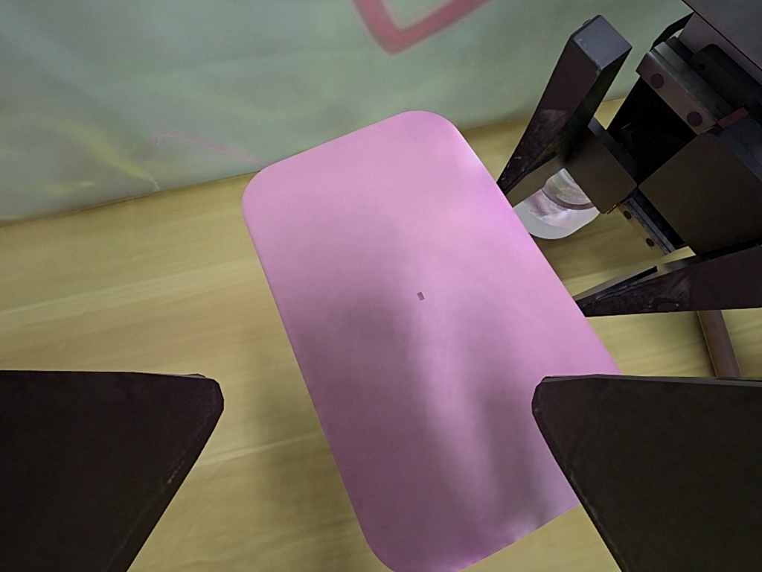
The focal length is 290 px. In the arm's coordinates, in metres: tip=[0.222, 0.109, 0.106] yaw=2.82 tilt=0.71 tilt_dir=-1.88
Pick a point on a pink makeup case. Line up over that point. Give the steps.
Pink makeup case: pixel (470, 294)
Where the gripper would land: (376, 370)
Offset right in the picture ≈ 0.041 m
Offset up in the picture ≈ 0.032 m
Picture right, in the arm's axes = (cos(yaw), sin(yaw)) = (cos(2.82), sin(2.82)) = (-0.949, 0.316)
Picture up, in the arm's axes = (-sin(yaw), cos(yaw)) = (-0.316, -0.949)
Move = offset right · picture right + offset up · picture up = 0.041 · (-0.949, 0.316) + 0.032 · (-0.316, -0.949) = (-0.049, -0.017) m
New position = tip + move = (0.222, 0.109) + (-0.049, -0.017) = (0.173, 0.092) m
Length of the move = √((-0.049)² + (-0.017)²) = 0.052 m
Already lined up (within 0.02 m)? 0.052 ≥ 0.02, so no
